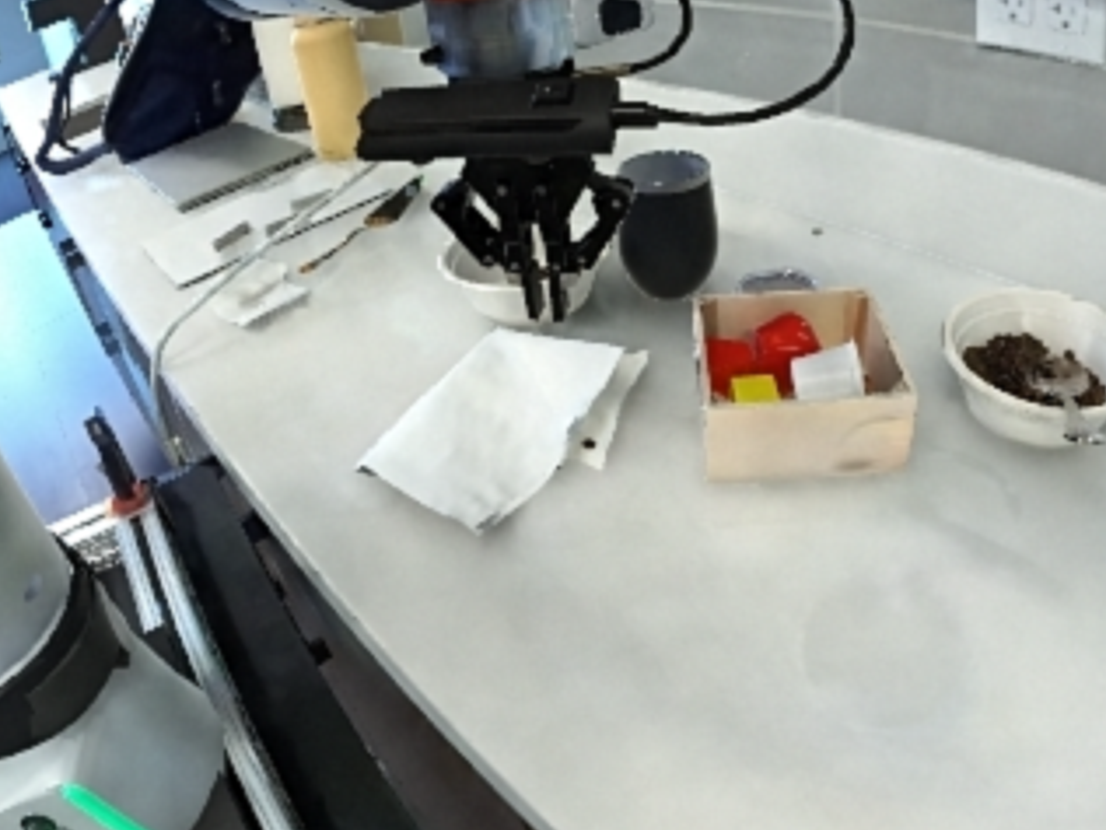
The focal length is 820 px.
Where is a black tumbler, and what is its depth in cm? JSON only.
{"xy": [684, 208], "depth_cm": 64.3}
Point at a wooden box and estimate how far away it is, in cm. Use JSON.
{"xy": [869, 443], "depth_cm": 47.3}
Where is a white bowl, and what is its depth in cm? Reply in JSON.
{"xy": [1002, 411], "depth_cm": 46.1}
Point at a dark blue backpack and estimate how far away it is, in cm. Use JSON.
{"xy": [162, 106], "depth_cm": 131.6}
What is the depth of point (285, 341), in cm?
73.6
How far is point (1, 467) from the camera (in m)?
0.28
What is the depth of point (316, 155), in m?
1.21
